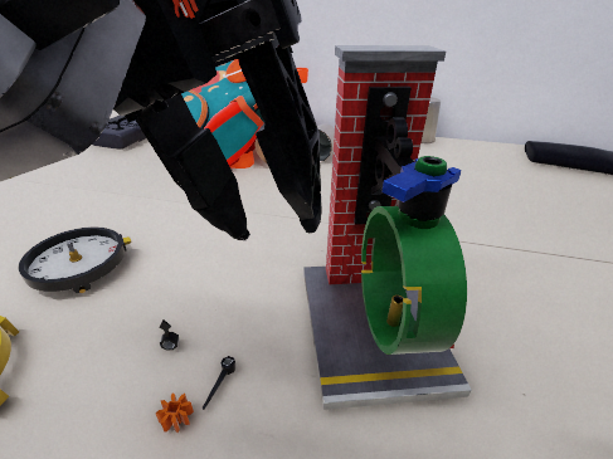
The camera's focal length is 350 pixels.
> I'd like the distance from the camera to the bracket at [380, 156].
257mm
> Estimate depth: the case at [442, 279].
188mm
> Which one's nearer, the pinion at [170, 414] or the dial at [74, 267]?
The pinion
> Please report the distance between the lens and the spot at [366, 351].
288mm
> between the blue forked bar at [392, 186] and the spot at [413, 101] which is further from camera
The spot at [413, 101]
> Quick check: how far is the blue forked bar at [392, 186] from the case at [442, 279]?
58mm
